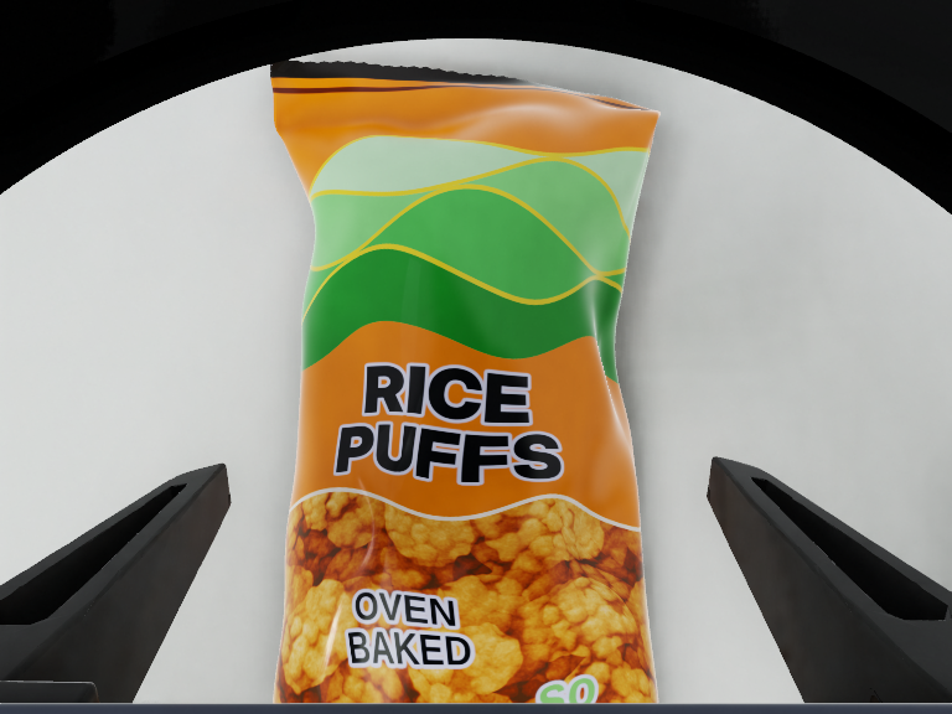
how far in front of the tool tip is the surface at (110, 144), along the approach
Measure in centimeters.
10.5
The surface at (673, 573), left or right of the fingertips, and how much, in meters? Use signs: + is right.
0.053
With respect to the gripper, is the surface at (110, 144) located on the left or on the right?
left
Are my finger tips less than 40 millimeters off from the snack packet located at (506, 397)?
yep
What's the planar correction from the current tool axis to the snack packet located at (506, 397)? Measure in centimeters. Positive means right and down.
[0.7, -1.1]
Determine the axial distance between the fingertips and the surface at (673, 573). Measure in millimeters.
38
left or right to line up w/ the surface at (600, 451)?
right
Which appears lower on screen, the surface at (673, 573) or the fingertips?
the surface at (673, 573)
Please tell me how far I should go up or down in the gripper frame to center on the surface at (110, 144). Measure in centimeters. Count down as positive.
-6.1
